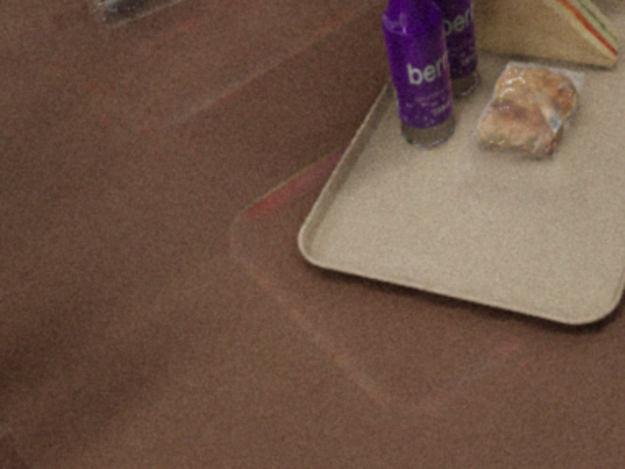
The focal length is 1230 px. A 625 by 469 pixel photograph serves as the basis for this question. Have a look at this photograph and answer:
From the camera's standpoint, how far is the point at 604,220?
0.980 meters

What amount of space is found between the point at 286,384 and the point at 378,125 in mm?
279

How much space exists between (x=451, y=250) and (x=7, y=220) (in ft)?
1.317

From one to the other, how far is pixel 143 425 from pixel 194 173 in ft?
0.874

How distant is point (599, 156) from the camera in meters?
1.028

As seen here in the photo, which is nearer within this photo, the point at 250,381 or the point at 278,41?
the point at 250,381

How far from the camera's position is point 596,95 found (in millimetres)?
1077

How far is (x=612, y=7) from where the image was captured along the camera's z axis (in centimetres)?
114.4

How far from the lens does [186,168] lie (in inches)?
43.91

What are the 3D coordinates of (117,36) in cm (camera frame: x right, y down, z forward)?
(-19.5, -19.8, 126.4)

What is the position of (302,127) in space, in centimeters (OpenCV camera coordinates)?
(-0.9, -9.7, 112.4)

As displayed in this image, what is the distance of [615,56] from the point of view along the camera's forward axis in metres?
1.094

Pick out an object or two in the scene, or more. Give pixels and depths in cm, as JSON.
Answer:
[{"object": "sandwich", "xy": [519, 13], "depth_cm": 109.2}]

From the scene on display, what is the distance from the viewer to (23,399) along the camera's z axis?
97.1 cm

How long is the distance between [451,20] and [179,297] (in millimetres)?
324

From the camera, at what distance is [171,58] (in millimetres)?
1225
